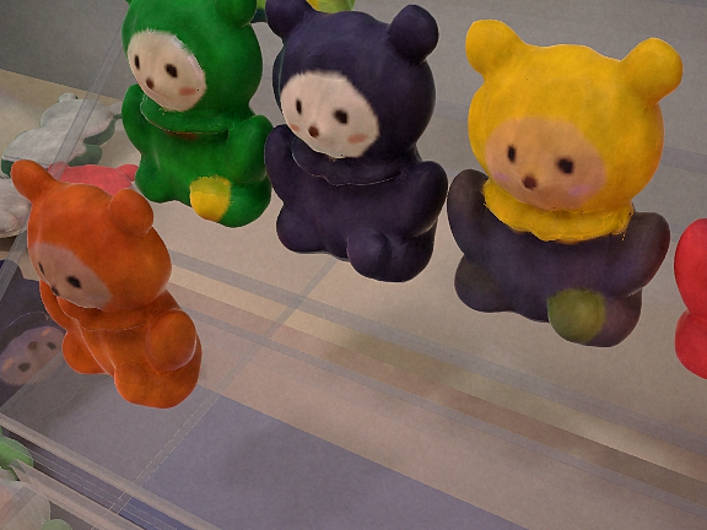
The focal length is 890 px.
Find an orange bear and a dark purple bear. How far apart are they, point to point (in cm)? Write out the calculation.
Orange bear: pixel (80, 248), depth ≈ 17.3 cm
Dark purple bear: pixel (379, 103), depth ≈ 16.2 cm
Difference across the image ≈ 6.3 cm
Depth difference = 17.3 - 16.2 = 1.1 cm
Total distance = √(difference across the image² + depth difference²) = √(6.3² + 1.1²) = 6.4 cm
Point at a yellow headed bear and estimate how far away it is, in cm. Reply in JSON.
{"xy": [581, 129], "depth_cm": 14.1}
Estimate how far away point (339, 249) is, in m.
0.188
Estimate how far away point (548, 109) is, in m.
0.143
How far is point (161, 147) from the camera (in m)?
0.203
